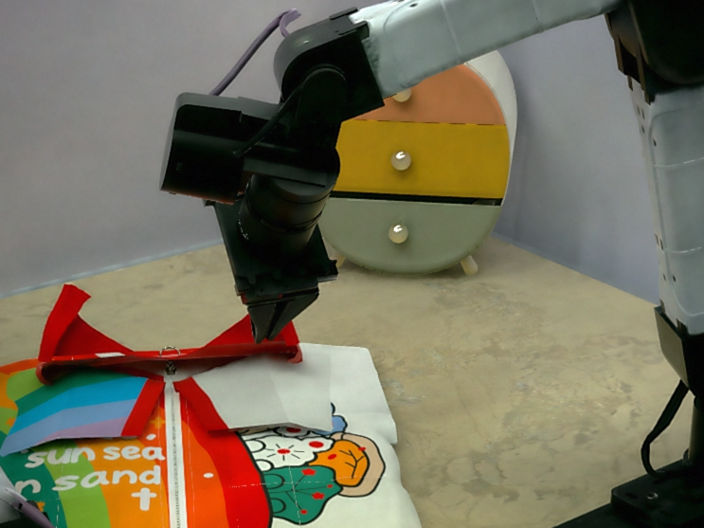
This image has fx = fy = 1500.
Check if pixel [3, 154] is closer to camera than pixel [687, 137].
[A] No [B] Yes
A
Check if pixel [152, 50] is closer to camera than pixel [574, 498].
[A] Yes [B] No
B
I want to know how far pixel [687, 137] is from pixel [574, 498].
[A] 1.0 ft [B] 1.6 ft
A
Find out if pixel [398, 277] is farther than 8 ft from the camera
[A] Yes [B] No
B
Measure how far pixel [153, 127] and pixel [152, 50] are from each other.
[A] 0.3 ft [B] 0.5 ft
A
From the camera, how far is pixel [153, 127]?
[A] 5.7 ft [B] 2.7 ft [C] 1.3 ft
A
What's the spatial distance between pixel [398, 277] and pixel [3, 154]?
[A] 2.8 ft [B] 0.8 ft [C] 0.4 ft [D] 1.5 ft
D
